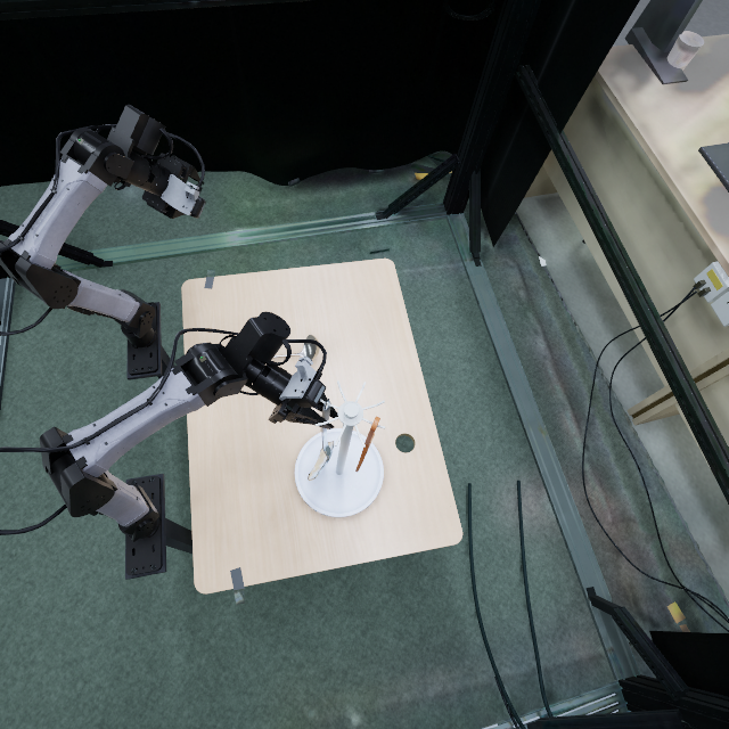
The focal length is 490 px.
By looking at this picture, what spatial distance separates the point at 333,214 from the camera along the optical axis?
2.276m

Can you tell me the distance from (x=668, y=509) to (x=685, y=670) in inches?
22.69

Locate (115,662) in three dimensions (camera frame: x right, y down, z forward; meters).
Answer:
(-0.749, 0.896, 1.489)

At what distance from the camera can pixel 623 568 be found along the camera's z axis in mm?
1713

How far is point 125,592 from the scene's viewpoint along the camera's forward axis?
5.145 ft

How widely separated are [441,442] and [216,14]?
170.0cm

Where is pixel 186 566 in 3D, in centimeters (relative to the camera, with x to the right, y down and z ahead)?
(-58.1, 65.9, 161.3)

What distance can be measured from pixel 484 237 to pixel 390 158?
580mm

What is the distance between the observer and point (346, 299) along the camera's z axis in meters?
1.373

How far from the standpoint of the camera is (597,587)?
166.3 cm

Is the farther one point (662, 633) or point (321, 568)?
point (662, 633)

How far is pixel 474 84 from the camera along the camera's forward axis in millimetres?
2091

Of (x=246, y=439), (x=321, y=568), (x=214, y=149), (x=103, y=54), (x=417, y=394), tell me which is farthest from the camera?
(x=214, y=149)

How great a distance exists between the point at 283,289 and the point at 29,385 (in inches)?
45.22

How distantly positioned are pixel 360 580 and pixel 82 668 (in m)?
0.865

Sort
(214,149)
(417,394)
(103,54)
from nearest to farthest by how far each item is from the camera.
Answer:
(417,394), (103,54), (214,149)

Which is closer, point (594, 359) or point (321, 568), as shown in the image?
point (321, 568)

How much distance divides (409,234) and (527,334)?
27.41 inches

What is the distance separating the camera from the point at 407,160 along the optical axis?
2.374 m

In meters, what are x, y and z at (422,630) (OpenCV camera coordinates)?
(0.184, 0.853, 1.586)

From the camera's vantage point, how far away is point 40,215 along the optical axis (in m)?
0.822

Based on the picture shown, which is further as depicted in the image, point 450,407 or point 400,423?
point 450,407

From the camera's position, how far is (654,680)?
1.475 metres
